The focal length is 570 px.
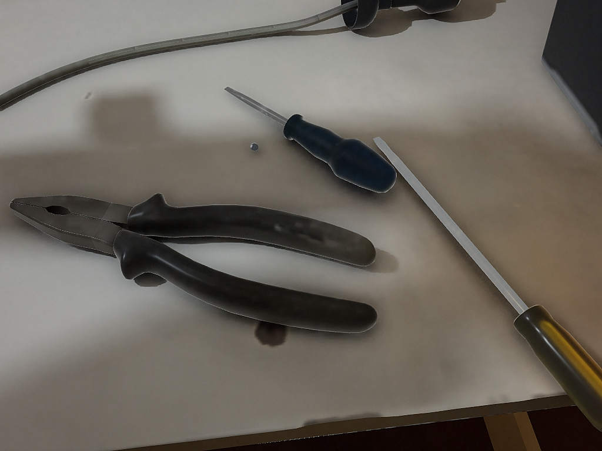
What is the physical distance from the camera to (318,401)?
0.280 m

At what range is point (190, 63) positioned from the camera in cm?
43.0

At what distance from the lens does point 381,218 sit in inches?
13.68

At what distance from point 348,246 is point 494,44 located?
0.802 ft

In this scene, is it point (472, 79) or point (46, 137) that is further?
point (472, 79)

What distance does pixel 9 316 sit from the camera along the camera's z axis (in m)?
0.304

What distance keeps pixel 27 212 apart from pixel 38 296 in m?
0.050

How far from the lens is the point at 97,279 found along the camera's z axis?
1.045 ft

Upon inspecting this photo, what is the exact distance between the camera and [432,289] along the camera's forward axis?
0.319 m

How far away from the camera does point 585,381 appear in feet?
0.880

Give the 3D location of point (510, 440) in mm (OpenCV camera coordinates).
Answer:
(320, 328, 867)

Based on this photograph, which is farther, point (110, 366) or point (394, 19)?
point (394, 19)

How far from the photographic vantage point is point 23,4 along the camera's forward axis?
47.1 centimetres

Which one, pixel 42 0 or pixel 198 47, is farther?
pixel 42 0

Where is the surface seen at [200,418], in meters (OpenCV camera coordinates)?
(-0.049, 0.093, 0.274)

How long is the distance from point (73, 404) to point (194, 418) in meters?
0.060

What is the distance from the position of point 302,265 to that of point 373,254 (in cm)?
4.2
